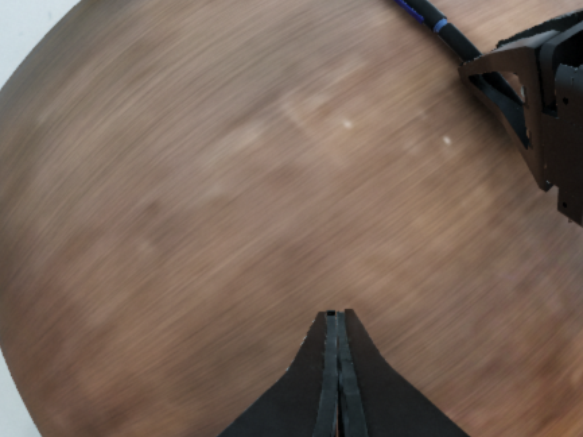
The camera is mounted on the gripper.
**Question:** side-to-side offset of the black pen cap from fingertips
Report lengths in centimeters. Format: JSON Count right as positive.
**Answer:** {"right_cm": 5.3}

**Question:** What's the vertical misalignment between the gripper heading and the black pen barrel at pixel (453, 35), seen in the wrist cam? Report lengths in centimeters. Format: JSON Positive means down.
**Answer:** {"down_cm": -9.7}

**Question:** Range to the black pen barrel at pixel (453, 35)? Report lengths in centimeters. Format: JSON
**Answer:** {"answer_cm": 16.0}

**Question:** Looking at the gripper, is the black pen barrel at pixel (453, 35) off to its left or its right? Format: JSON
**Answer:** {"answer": "right"}

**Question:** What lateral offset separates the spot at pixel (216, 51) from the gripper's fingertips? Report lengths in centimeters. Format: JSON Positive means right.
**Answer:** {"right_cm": -7.6}

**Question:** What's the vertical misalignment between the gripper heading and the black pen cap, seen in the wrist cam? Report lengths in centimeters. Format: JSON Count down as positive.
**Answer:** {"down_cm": -11.2}

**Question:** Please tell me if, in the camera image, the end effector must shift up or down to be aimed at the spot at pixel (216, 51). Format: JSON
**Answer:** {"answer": "up"}

